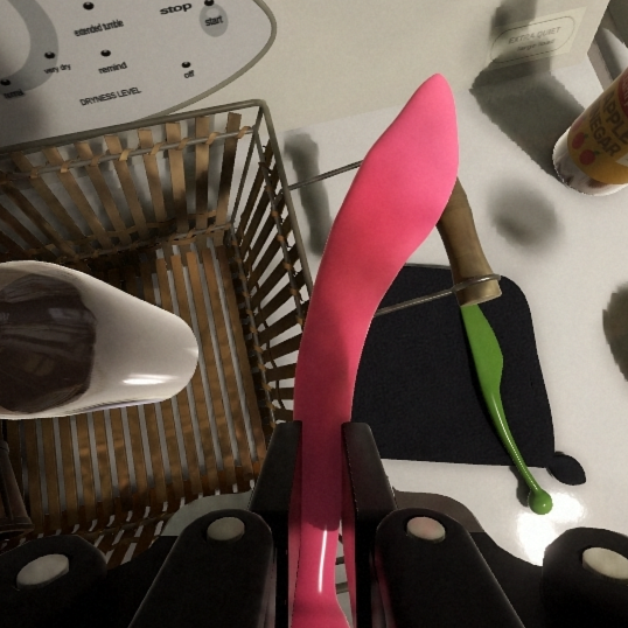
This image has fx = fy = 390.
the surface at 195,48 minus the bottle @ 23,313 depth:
12.1 cm.
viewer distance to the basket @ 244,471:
26.7 cm.
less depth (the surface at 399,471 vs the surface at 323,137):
The surface at 399,471.
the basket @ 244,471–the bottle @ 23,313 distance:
18.0 cm.
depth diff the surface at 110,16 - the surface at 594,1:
-5.0 cm.
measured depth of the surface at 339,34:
26.4 cm.
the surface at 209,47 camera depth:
25.4 cm.
